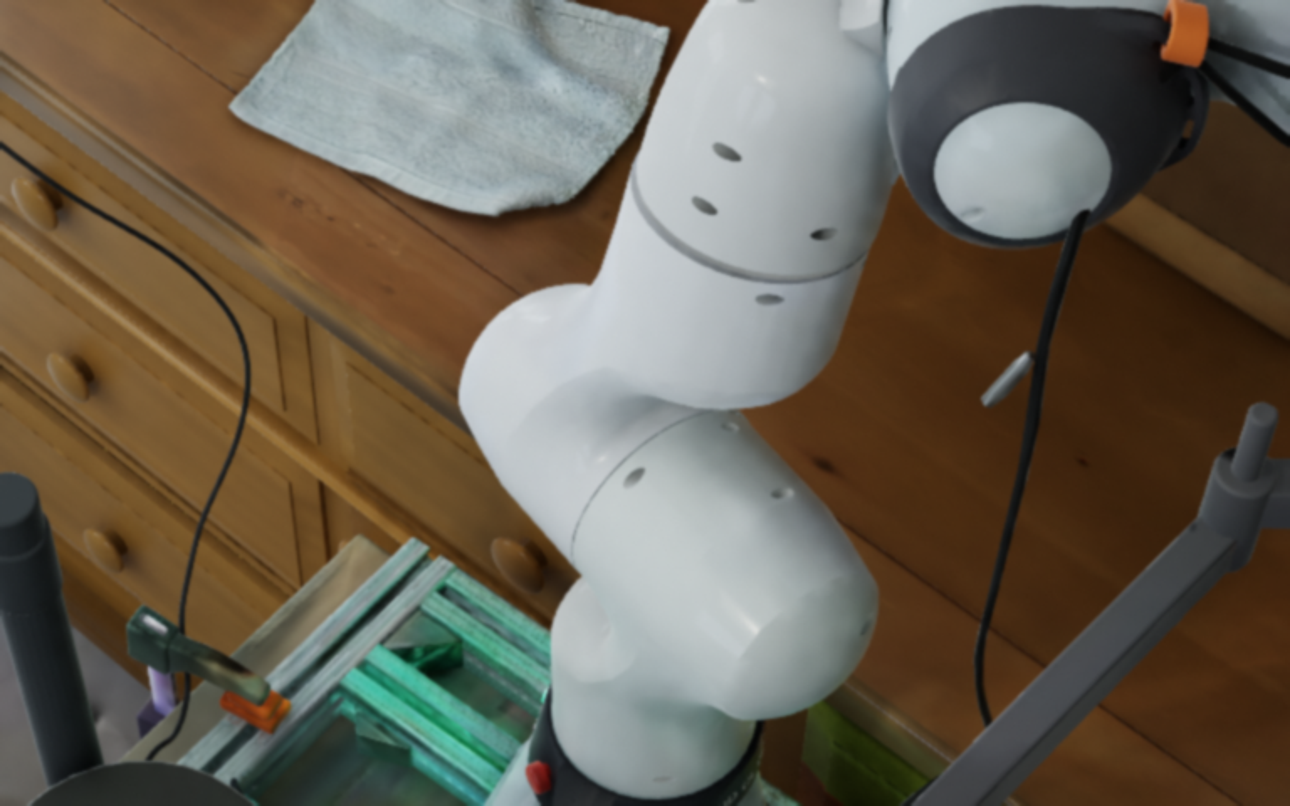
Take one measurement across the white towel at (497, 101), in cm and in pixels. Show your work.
Real span: about 24.6 cm
Edges: (279, 47), (629, 134)
Span in the image = sqrt((629 - 279)^2 + (134 - 47)^2) = 361 px
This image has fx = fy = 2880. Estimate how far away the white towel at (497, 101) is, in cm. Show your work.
Distance = focal length * real span / span in the image = 2880 * 24.6 / 361 = 196.3 cm
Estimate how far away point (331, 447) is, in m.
2.065
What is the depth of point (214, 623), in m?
2.415
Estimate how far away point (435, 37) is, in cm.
194.1
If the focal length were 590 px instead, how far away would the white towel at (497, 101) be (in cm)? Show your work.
Distance = focal length * real span / span in the image = 590 * 24.6 / 361 = 40.2 cm
